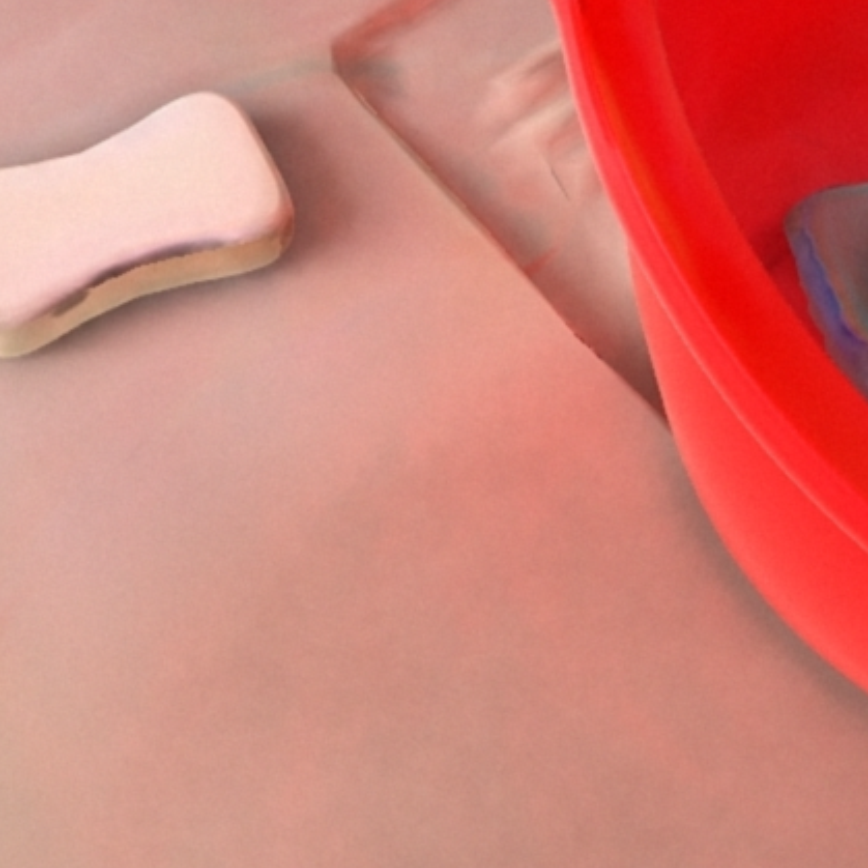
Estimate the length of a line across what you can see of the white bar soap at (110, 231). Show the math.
True span ≈ 4.1 cm
Endpoints: (81, 151), (135, 298)
Span in pixels = √((135 − 81)² + (298 − 151)²) = 157 px
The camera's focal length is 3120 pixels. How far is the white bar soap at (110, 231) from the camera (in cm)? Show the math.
Depth = focal length × true span / span in pixels = 3120 × 4.1 / 157 = 81.5 cm
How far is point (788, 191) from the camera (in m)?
0.848
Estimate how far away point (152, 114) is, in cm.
80.2
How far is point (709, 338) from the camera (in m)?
0.637
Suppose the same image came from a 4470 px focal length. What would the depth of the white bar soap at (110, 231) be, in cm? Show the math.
Depth = focal length × true span / span in pixels = 4470 × 4.1 / 157 = 116.7 cm
